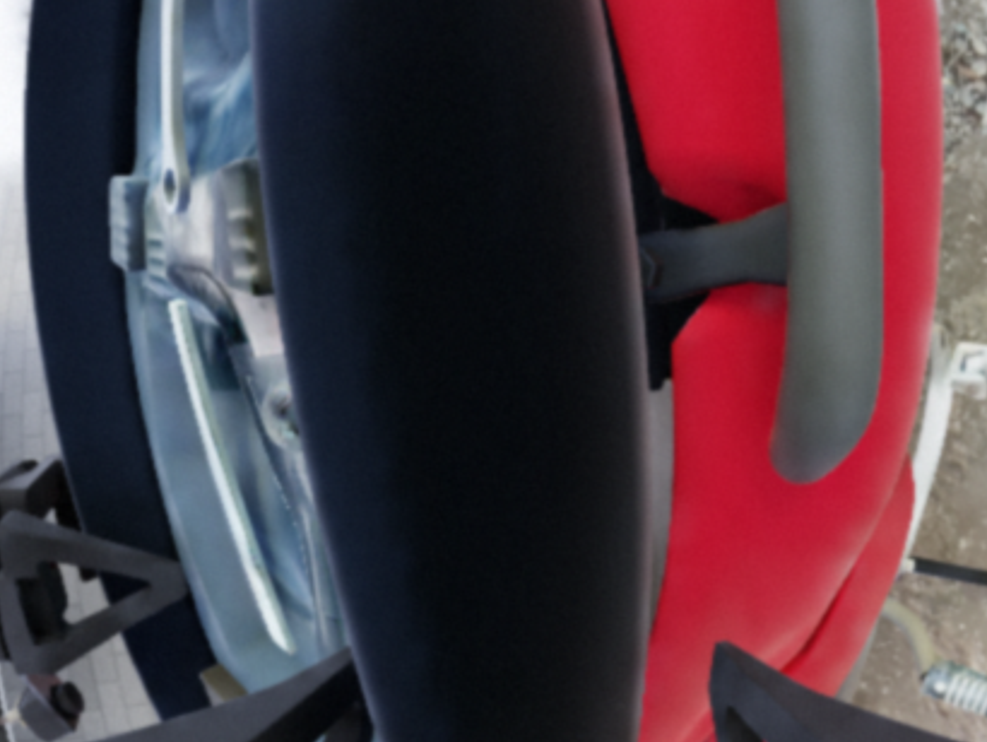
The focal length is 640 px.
- In this wrist-cam shot, is the silver bar right of the fingers?
= No
- Ignoring left-right and up-down, how far ahead of the fingers along the approach axis is the silver open end wrench at (174,143) (mm)? Number only.
= 52
- I need to line up with the silver open end wrench at (174,143). How far sideways (mm)? Number only. Positive means left.
= +104
- How far above or below the gripper's pointing line is the silver open end wrench at (174,143) in the wrist camera image (mm)? Number only. Use signs: + is up.
= +115
